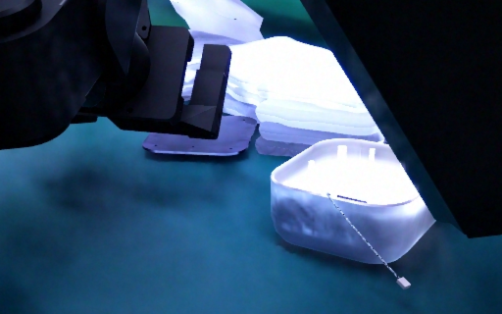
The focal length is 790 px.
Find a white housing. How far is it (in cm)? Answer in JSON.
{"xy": [330, 178], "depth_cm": 54.6}
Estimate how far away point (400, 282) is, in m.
0.408
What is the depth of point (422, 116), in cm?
22.8
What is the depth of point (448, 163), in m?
0.238
